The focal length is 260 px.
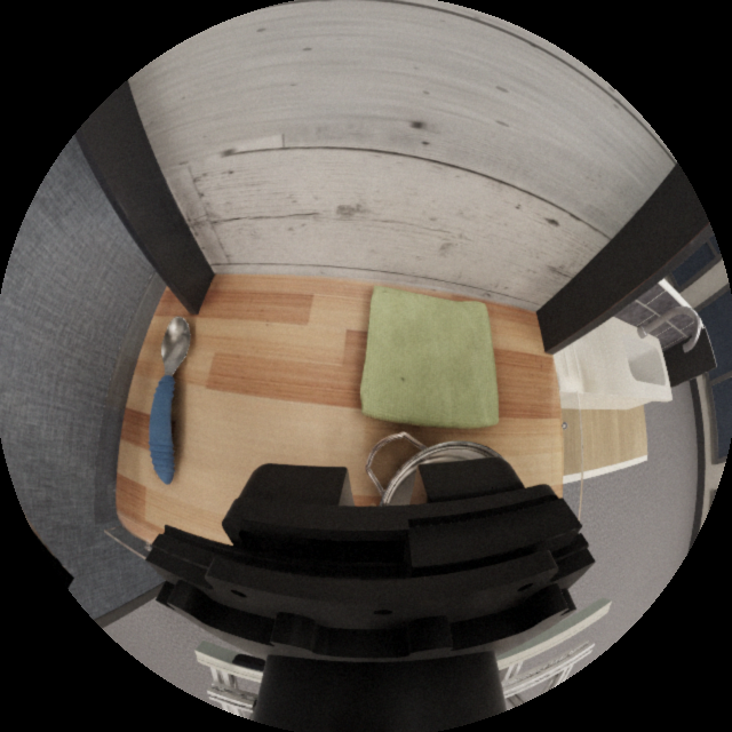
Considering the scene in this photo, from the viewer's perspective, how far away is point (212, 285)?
20.4 cm

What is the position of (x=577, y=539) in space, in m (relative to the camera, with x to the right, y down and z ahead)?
(0.038, 0.031, 0.027)

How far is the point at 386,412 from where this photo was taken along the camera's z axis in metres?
0.170

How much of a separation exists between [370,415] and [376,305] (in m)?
0.085

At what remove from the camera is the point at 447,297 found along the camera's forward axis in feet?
0.713

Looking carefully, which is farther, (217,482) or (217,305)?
(217,305)

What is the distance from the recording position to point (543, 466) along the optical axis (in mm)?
171

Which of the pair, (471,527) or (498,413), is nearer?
(471,527)

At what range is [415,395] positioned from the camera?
17.6 centimetres

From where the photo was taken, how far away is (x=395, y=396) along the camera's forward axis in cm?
17.4

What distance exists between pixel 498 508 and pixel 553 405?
0.219 metres

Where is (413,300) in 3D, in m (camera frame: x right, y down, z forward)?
(0.039, -0.054, 0.202)

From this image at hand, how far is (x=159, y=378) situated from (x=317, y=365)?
0.142 meters

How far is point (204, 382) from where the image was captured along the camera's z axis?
0.569 feet

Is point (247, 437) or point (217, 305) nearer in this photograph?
point (247, 437)

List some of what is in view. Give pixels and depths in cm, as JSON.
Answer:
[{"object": "green cloth", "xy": [426, 371], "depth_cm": 18.3}, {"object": "blue spoon", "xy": [181, 342], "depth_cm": 18.0}]

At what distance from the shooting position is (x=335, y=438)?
0.169m

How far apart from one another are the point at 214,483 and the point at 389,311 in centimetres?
18.6
